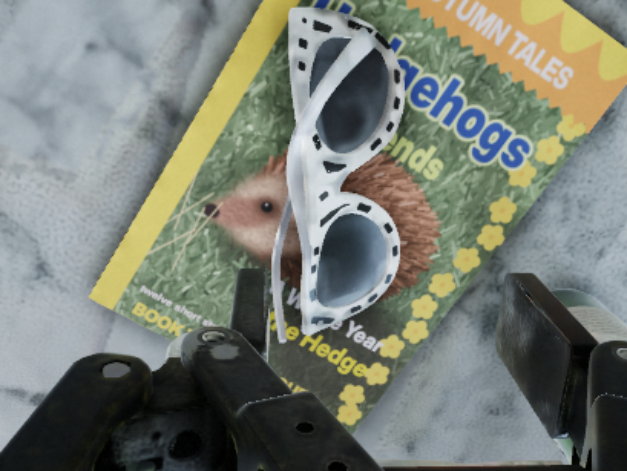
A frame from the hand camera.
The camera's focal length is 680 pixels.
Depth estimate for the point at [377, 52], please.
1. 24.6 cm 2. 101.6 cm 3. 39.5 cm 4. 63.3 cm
1.
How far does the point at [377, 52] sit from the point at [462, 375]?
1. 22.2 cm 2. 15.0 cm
2.
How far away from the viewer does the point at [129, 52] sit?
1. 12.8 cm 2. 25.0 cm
2.
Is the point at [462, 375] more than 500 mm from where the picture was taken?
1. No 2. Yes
1.
